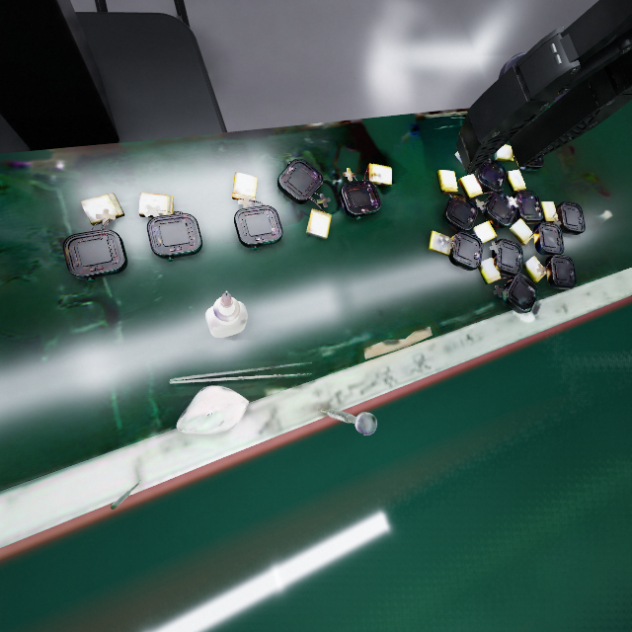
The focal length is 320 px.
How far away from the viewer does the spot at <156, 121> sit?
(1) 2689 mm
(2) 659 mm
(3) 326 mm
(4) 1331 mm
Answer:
(2)
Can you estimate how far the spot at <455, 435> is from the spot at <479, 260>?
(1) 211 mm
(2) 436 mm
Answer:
(1)
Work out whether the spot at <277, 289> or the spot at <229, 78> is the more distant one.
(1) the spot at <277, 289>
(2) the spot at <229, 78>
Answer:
(2)
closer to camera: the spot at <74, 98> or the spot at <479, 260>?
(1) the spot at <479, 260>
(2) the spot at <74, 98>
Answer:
(1)
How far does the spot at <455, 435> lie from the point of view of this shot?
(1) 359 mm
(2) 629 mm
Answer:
(1)
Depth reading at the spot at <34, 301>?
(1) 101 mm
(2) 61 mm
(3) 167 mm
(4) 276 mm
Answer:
(4)
